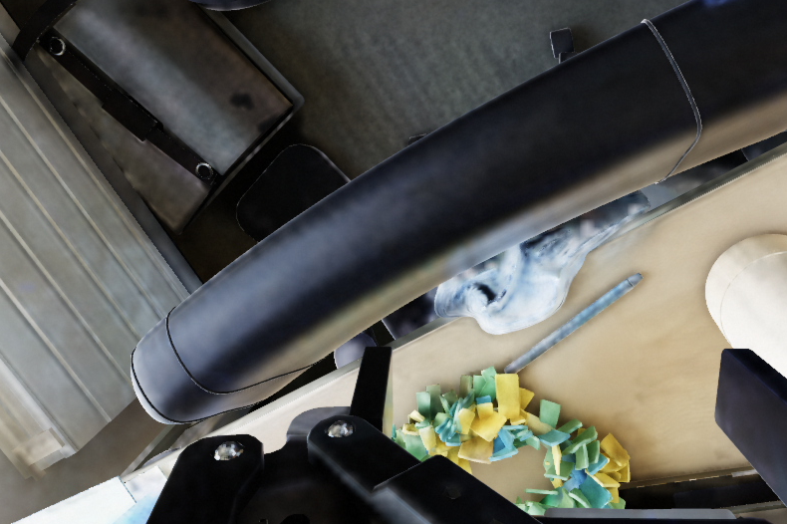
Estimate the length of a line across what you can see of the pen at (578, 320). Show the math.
Physical size: about 14.3 cm
Opposite edges: (506, 373), (641, 274)
Size in the image = sqrt((641 - 506)^2 + (373 - 274)^2) = 167 px
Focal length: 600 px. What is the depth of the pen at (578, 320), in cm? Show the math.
Depth = focal length * physical size / size in the image = 600 * 14.3 / 167 = 51.4 cm
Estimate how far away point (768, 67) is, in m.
0.30
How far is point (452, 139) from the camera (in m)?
0.33
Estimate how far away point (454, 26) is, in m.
1.18
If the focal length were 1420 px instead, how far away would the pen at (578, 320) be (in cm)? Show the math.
Depth = focal length * physical size / size in the image = 1420 * 14.3 / 167 = 121.6 cm
